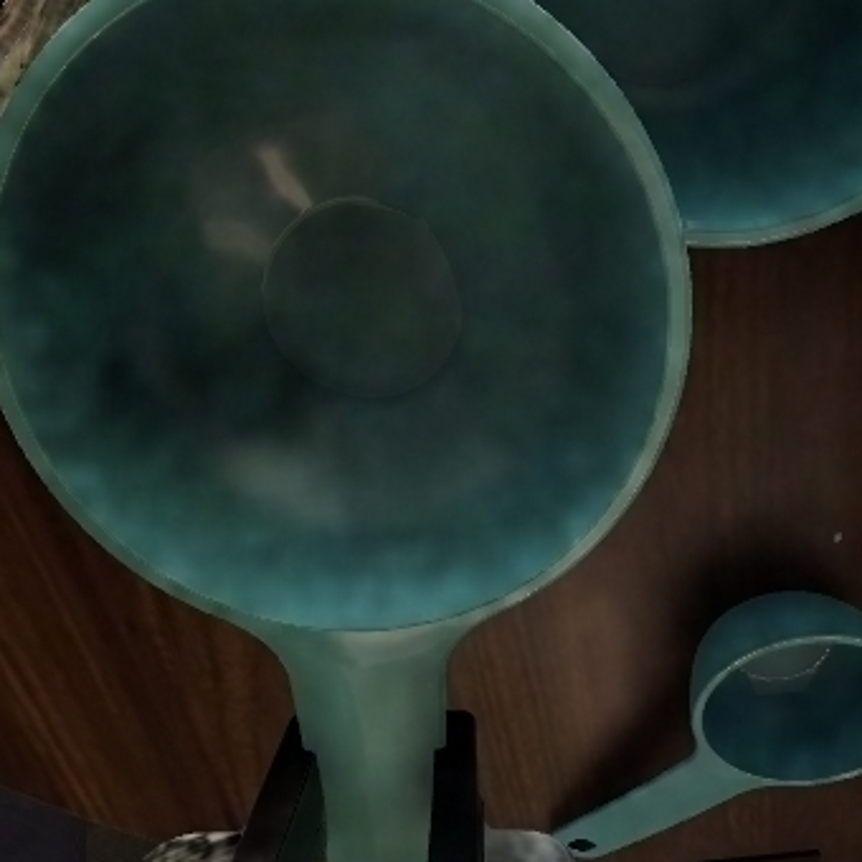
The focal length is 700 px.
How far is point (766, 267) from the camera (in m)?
0.174
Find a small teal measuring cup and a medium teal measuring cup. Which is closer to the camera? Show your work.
Small teal measuring cup: at (766, 721), depth ≈ 22.5 cm
Medium teal measuring cup: at (386, 229), depth ≈ 10.8 cm
Depths: 10.8 < 22.5
Answer: medium teal measuring cup
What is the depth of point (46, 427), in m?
0.088
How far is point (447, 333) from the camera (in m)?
0.114
